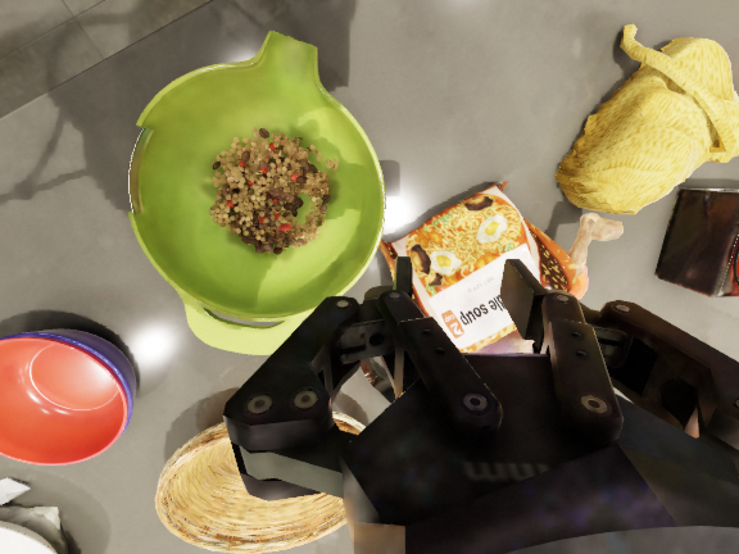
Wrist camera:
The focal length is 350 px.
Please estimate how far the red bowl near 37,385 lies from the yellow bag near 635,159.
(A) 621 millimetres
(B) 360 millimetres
A
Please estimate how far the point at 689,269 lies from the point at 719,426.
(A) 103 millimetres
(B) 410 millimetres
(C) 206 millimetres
B
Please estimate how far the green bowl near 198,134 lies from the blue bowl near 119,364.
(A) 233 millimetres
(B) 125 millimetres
A
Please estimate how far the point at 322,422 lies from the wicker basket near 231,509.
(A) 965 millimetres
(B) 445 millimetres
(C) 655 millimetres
B
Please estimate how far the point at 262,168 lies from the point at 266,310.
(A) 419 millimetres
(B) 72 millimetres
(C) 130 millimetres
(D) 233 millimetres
C
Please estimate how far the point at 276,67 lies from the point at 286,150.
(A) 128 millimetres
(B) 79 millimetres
B
